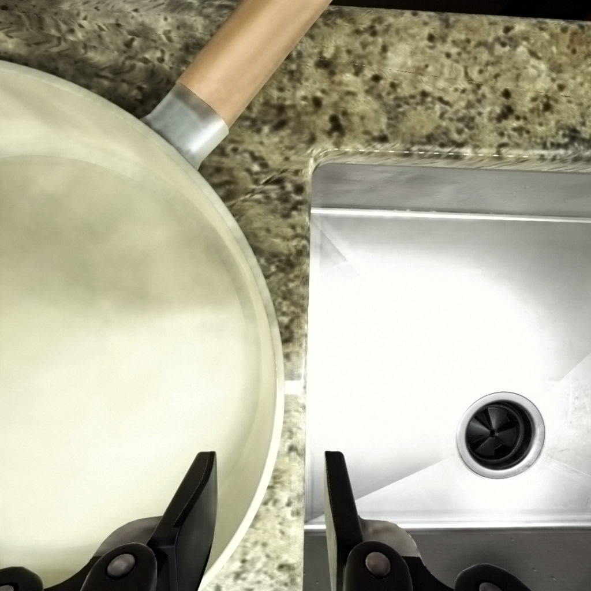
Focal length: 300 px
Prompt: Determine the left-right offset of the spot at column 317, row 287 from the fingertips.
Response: Right by 35 mm.

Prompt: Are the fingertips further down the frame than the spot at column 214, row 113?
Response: Yes.

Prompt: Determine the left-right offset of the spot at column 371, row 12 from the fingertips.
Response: Right by 55 mm.

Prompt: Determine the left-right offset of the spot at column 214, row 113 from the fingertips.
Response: Left by 28 mm.

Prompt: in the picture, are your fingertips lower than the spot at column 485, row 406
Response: Yes.

